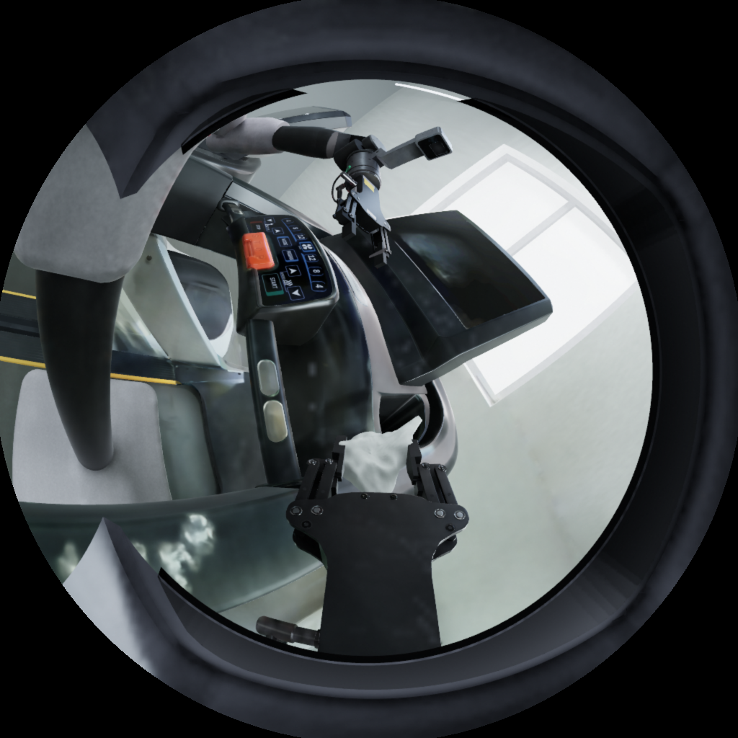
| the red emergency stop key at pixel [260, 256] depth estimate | 0.378 metres. |
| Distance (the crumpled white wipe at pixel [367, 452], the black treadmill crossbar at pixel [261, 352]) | 0.212 metres. |
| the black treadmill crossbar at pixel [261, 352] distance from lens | 0.311 metres. |
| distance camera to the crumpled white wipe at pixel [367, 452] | 0.167 metres. |
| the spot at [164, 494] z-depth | 0.501 metres. |
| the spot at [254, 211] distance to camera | 0.631 metres. |
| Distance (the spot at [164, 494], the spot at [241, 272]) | 0.637 metres. |
